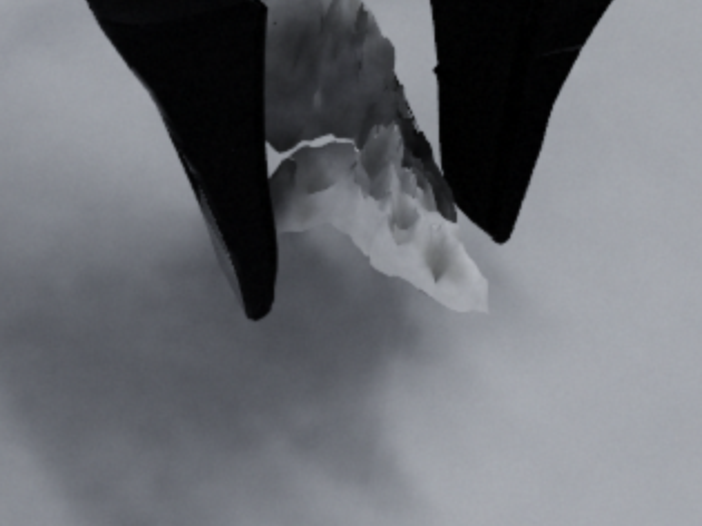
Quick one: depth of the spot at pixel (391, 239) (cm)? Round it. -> About 18 centimeters
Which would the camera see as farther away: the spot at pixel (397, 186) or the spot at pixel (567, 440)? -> The spot at pixel (567, 440)
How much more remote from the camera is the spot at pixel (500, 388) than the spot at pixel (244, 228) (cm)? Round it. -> About 6 centimeters
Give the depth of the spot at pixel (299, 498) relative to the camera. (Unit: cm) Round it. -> About 22 centimeters
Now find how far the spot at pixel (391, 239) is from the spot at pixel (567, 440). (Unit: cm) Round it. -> About 8 centimeters
